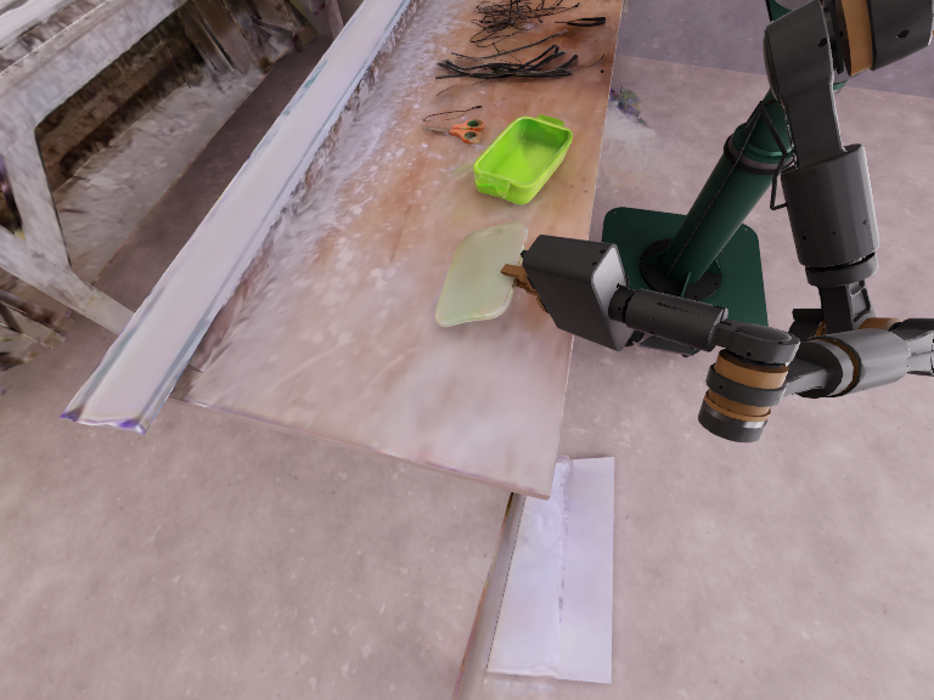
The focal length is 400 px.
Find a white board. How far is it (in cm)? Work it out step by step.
Pixel: (561, 532)
Edges: (508, 569), (612, 570)
Apparent size = √((612 - 508)² + (570 - 569)²) = 104 px
True size ≈ 28.8 cm
Depth = focal length · true size / apparent size = 400 · 28.8 / 104 = 110.8 cm
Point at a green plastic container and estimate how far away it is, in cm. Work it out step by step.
Pixel: (506, 171)
Edges: (497, 136), (548, 179)
Apparent size = √((548 - 497)² + (179 - 136)²) = 67 px
True size ≈ 11.8 cm
Depth = focal length · true size / apparent size = 400 · 11.8 / 67 = 70.4 cm
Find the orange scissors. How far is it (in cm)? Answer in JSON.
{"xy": [473, 130], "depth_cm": 74.8}
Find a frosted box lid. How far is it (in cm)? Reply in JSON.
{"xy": [471, 280], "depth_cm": 54.9}
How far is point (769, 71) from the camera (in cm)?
42.1
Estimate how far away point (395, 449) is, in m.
0.486
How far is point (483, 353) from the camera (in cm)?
54.1
